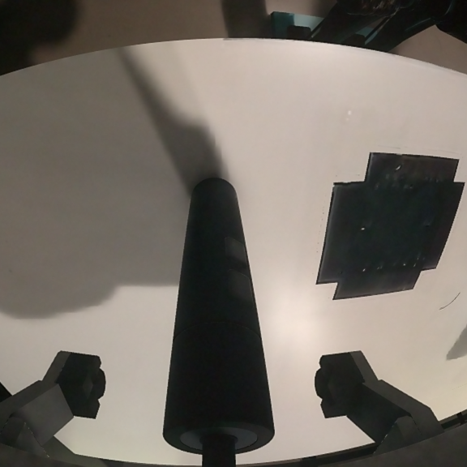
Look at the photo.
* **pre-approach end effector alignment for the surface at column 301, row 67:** 2.4 inches right and 4.8 inches up
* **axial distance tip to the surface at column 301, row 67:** 5.0 inches
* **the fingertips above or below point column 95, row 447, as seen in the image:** above
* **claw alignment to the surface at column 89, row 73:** 3.2 inches left and 4.7 inches up
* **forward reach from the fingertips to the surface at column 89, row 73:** 5.0 inches
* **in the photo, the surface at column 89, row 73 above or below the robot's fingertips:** above
